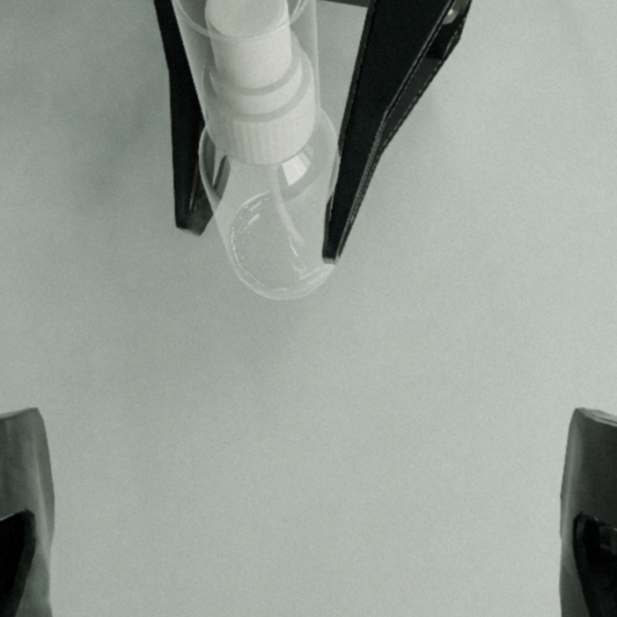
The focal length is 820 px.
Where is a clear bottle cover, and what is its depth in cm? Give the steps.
Position in the image: (240, 88)
Edges: (187, 58), (315, 26)
Apparent size = sqrt((315 - 187)^2 + (58 - 26)^2) = 132 px
Real size ≈ 2.2 cm
Depth = focal length * real size / apparent size = 820 * 2.2 / 132 = 13.7 cm
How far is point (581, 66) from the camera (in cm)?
28.1
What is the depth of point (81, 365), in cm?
25.8
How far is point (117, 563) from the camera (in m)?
0.242
